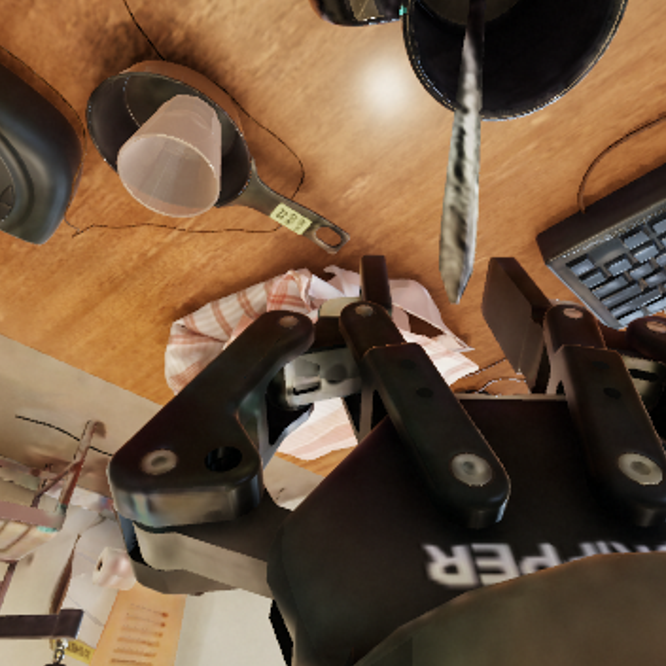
Say the move that gets the fingers lined up with the small clear cup at (171, 154). In millimeters, please. Leave out the unit. Use signs: + is left and down.
Answer: [+135, -7]
Quick one: in the hand's frame, is the metal utensil at (468, 163) up or down from the tool line, and how far? In millimeters, please. Leave out the unit. Positive means down.
Answer: -25
From the wrist camera view, how far is the black measuring cup at (125, 114) from the fingertips? In millimeters, please. Leave out the unit.
Answer: 242
Left or right: where is the metal utensil at (468, 163) relative to the jaws?
Answer: right
How far left/right must the TCP travel to sit in line with point (396, 0)? In millimeters, please. Leave out the unit. Positive means left.
Answer: +8
